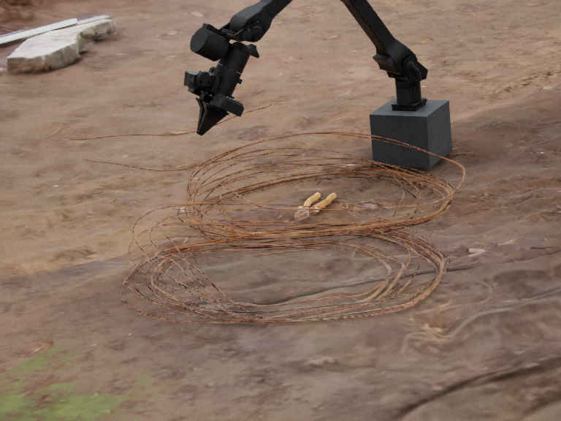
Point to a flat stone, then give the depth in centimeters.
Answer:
(58,42), 589.7 centimeters

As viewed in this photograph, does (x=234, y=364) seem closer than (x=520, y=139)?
Yes

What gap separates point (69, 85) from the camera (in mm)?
5655

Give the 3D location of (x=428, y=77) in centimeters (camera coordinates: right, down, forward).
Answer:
(39.1, -35.1, 548.8)

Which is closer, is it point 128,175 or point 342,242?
point 342,242

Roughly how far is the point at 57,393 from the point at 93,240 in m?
0.919

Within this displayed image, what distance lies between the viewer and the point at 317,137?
16.563 feet

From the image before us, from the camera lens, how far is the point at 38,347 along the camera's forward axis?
3750mm

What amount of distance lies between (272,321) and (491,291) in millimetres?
433

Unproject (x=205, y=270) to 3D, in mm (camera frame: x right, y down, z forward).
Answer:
(-147, 118, 4065)

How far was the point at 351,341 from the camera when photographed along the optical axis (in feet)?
11.922

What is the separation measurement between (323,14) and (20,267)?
2.206 meters

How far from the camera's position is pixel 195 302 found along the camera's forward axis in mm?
3875

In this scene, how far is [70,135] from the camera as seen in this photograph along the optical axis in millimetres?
5194

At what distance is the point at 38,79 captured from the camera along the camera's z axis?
571.6 cm

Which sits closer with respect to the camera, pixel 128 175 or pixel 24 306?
pixel 24 306

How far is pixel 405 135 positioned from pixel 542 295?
1.011 metres

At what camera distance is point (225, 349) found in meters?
3.623

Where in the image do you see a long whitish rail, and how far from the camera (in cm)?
[8,39], 608.6 cm
